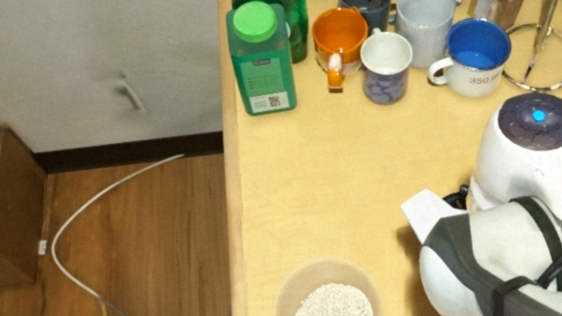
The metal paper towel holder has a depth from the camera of 43.3 inches.
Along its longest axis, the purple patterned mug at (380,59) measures 4.6 inches.
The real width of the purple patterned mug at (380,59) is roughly 3.0 inches.
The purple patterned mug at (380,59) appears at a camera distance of 44.3 inches.
